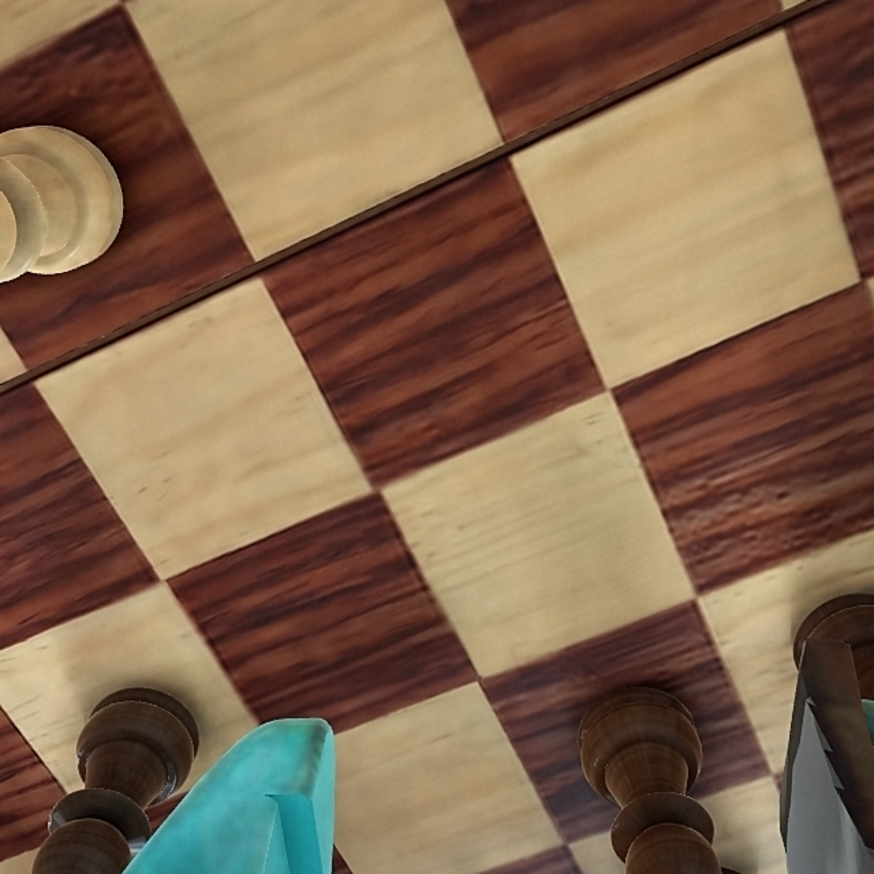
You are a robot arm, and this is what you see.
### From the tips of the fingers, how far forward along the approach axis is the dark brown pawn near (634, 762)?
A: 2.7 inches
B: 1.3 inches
B

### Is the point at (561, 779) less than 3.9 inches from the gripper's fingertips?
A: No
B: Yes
B

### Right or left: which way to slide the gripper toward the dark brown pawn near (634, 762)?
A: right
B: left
A

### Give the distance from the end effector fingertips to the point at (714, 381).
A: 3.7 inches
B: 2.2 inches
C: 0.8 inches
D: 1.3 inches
B

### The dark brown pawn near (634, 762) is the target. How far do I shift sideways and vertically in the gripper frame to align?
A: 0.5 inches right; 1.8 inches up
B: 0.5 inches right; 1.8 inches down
B

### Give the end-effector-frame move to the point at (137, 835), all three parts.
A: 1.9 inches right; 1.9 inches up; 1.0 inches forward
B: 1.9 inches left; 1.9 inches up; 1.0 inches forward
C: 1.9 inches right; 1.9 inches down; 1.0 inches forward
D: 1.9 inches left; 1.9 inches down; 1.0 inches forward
D

